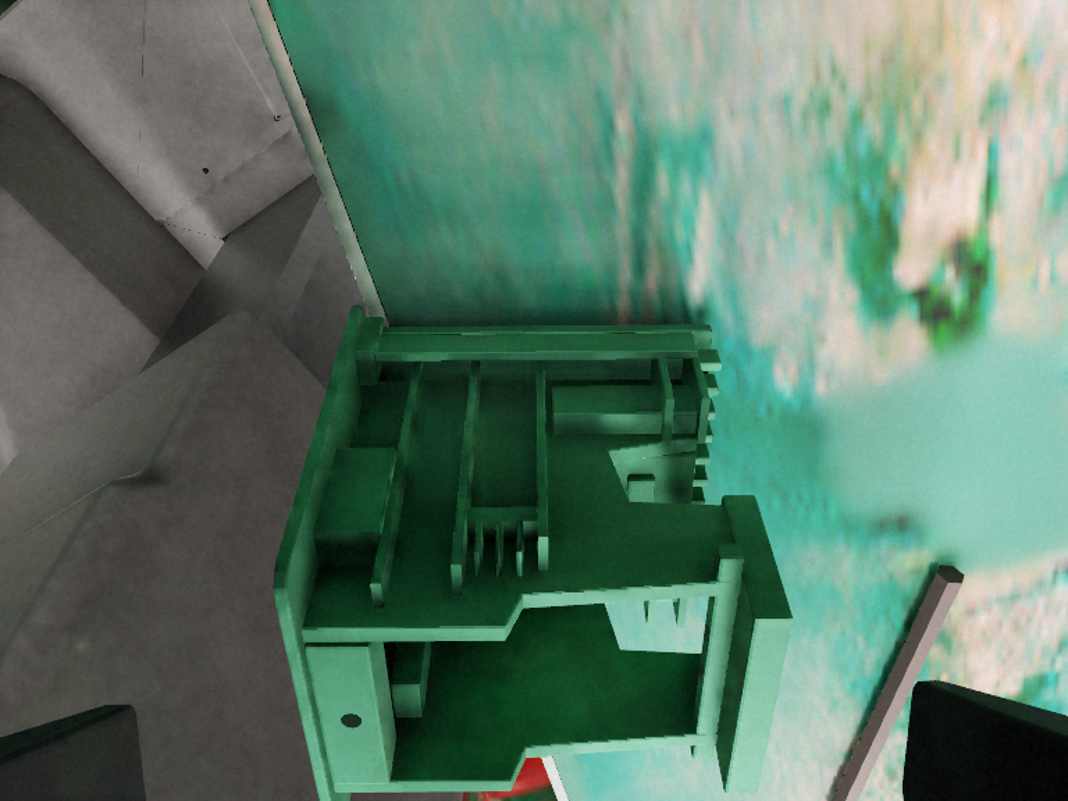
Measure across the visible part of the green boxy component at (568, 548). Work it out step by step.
True span: about 5.8 cm
Edge pixels: (278, 554), (770, 545)
Span in the image = sqrt((770 - 278)^2 + (554 - 545)^2) = 492 px
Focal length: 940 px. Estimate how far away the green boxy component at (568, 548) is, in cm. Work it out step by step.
Distance = focal length * true span / span in the image = 940 * 5.8 / 492 = 11.1 cm
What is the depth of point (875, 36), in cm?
12.6
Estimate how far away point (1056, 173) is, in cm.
13.7
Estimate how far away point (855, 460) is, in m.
0.166
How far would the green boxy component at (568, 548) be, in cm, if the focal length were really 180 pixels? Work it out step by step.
Distance = focal length * true span / span in the image = 180 * 5.8 / 492 = 2.1 cm
